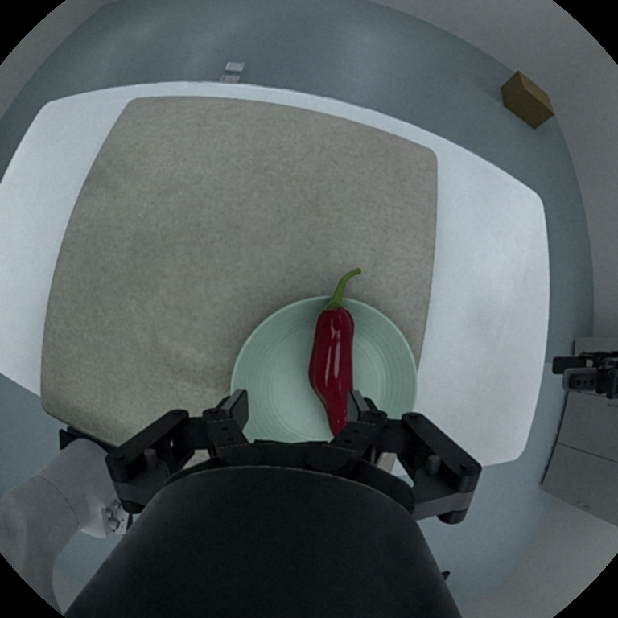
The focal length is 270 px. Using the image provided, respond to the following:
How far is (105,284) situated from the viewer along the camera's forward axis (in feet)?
0.857

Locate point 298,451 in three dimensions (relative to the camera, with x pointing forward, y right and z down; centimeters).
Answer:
(9.5, -0.4, 5.5)

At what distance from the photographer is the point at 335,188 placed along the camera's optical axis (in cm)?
30.7

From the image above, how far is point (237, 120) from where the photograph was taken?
0.974 feet

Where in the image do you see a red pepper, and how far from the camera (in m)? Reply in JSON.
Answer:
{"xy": [332, 320], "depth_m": 0.241}

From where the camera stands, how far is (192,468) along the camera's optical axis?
7.7 centimetres

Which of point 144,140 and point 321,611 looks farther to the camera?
point 144,140

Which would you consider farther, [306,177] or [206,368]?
[306,177]

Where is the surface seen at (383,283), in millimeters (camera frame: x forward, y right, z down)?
(307, 86, -29)

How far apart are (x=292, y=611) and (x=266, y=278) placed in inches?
11.19

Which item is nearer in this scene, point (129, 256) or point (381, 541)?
point (381, 541)

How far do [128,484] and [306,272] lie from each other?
0.257 m

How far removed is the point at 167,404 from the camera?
0.865 feet

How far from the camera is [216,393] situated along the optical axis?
27.3 centimetres

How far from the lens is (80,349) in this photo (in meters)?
0.250

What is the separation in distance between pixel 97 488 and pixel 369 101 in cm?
190.7

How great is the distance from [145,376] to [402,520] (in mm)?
304

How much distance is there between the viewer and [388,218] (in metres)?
0.314
